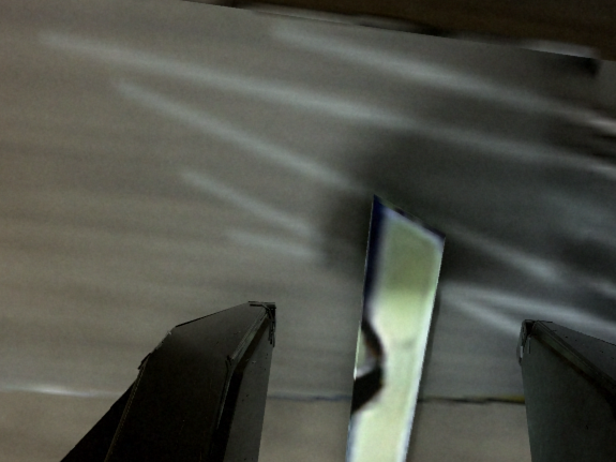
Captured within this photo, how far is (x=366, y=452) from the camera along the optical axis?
13.0cm

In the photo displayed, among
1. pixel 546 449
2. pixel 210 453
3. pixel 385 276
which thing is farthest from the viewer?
pixel 385 276

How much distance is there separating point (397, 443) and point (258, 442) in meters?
0.04

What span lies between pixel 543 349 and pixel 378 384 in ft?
0.12

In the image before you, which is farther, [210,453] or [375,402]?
[375,402]

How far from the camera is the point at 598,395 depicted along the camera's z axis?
0.231 feet

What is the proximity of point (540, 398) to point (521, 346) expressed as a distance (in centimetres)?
1.0

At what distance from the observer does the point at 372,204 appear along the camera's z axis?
0.333 feet

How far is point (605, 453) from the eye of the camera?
0.222 ft

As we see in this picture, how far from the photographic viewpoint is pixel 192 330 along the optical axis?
8.0 centimetres

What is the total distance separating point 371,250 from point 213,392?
44 millimetres

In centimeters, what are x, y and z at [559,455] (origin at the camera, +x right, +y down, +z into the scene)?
(2.5, 2.2, 8.0)

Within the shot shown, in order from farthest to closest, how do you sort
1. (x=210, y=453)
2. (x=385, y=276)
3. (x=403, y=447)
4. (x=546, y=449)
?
1. (x=403, y=447)
2. (x=385, y=276)
3. (x=546, y=449)
4. (x=210, y=453)

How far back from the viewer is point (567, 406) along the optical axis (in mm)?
79

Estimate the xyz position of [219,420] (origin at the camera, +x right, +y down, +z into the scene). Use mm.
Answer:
(-7, 15, 63)

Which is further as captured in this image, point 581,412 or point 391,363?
point 391,363

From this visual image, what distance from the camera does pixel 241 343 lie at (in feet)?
0.25

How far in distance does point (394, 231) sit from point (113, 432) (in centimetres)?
4.6

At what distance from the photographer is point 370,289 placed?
109mm

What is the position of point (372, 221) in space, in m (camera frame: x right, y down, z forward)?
(0.008, -0.001, 0.102)

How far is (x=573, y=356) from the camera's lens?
8.1 cm

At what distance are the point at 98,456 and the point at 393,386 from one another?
61 millimetres
